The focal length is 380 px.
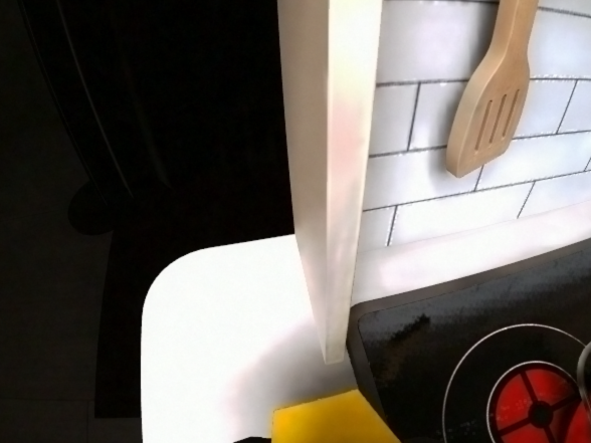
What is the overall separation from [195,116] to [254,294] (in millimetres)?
869

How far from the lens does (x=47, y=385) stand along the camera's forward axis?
702 mm

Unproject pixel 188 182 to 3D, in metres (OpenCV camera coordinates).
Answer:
(-0.311, -0.111, 1.080)

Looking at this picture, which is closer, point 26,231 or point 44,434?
point 44,434

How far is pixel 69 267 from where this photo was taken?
917 mm

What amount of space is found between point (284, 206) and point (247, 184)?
0.141 m

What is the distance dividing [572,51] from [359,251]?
16.6 cm

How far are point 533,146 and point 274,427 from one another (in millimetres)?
195

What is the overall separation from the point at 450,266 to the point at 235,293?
129 mm

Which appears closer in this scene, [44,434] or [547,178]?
[547,178]

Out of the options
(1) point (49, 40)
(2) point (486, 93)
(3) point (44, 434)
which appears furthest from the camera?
(1) point (49, 40)

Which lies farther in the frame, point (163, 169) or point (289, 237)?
point (163, 169)

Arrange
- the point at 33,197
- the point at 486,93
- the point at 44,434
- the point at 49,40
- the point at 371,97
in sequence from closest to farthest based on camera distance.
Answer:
the point at 371,97 → the point at 486,93 → the point at 44,434 → the point at 49,40 → the point at 33,197

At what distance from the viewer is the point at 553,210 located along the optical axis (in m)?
0.240

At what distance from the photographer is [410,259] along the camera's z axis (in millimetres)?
224

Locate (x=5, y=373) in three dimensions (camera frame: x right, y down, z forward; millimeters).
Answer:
(-721, 382, 711)

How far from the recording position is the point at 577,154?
0.198m

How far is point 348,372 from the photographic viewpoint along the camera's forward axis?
0.598 feet

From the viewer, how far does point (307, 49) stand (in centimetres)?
8.1

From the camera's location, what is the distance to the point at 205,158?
109.7cm

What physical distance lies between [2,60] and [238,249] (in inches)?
62.56

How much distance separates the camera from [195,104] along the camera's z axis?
958 mm

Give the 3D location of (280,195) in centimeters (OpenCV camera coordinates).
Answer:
(-4.0, -7.1, 103.9)
